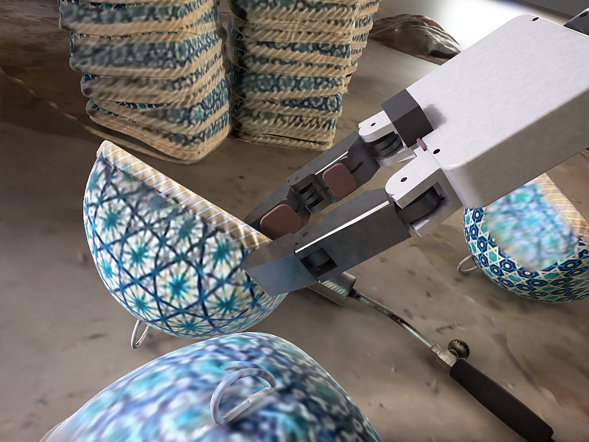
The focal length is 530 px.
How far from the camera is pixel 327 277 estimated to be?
38.9 cm

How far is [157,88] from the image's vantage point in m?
0.803

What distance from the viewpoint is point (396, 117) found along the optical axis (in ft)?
1.236

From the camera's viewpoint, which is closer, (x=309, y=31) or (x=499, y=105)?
(x=499, y=105)

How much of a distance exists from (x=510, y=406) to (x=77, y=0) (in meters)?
0.768

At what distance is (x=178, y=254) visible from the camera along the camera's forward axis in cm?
44.4

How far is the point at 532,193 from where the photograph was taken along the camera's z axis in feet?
2.213

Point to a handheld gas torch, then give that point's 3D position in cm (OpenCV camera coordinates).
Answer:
[449, 358], at (17.7, 15.7, 60.5)

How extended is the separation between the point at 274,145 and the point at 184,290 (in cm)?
60.2

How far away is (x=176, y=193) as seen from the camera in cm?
44.6

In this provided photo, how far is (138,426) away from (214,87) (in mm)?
672

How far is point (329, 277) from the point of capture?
1.277 feet

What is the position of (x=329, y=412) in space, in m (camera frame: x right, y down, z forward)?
(0.021, 0.116, 0.322)

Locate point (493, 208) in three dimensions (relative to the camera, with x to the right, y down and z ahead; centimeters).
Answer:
(26.4, -1.6, 70.5)

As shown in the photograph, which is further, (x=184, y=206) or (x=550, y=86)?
(x=184, y=206)

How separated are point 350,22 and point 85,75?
441 mm

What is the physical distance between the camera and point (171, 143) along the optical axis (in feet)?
2.792

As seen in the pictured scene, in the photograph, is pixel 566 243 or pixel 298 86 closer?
pixel 566 243
